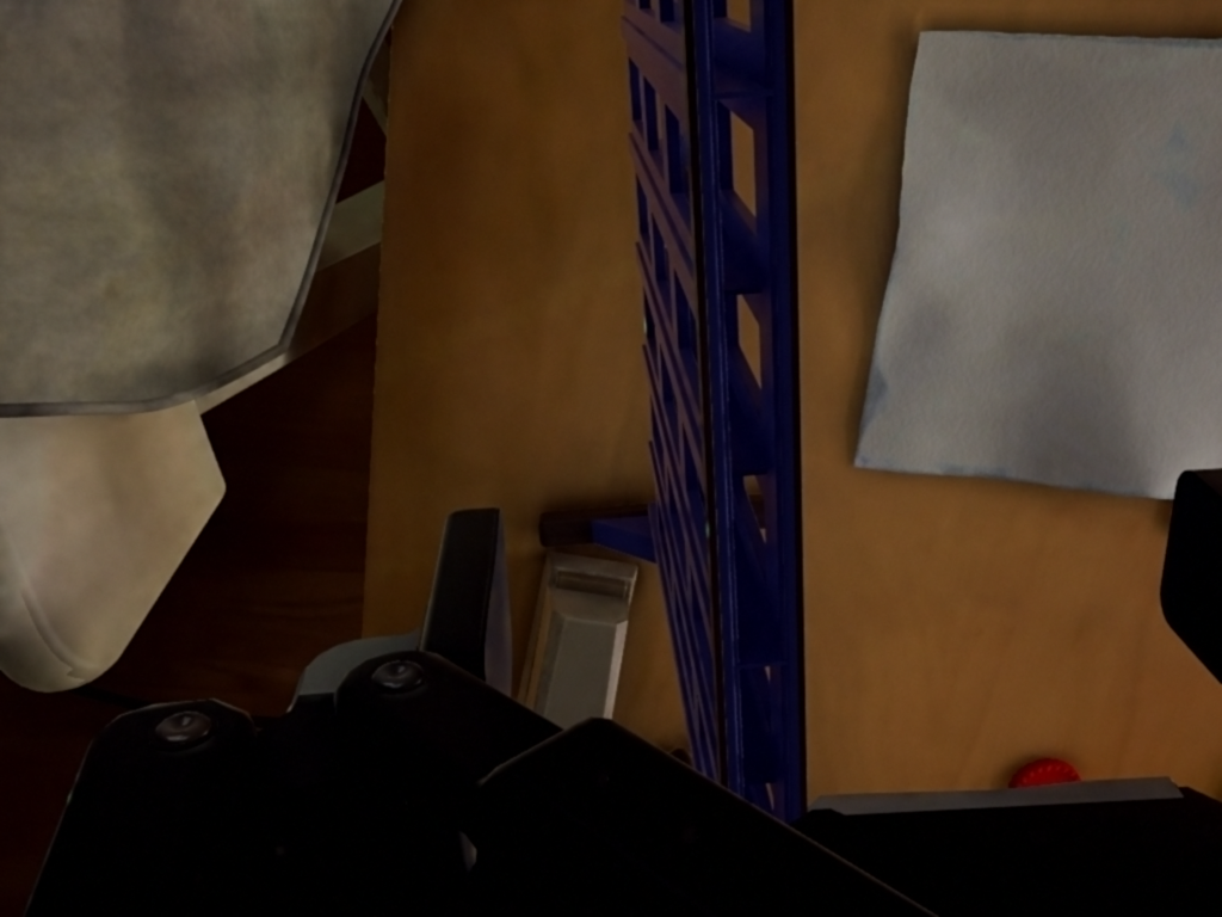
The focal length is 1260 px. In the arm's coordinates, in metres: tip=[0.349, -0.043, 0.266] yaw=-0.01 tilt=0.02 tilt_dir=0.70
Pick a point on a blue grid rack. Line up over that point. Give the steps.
Blue grid rack: at (701, 548)
Spot straight below the gripper: (651, 170)
Offset right in the picture ~ -0.008 m (measured parallel to the ground, though from here the point appears right of the landing spot)
Offset up in the picture ~ -0.045 m
Picture right, in the arm's axes = (cos(yaw), sin(yaw)) = (cos(-0.01), sin(-0.01)) = (1.000, -0.010)
Picture up, in the arm's axes = (-sin(yaw), cos(yaw)) = (0.010, 1.000)
Move = offset right * picture right + offset up * picture up = -0.008 * (1.000, -0.010) + (-0.045) * (0.010, 1.000) = (-0.008, -0.045) m
Target = tip + move = (0.349, -0.043) + (-0.008, -0.045) = (0.341, -0.088) m
Length of the move = sqrt((-0.008)**2 + (-0.045)**2) = 0.046 m
Lined up already (within 0.02 m)? 0.046 >= 0.02, so no
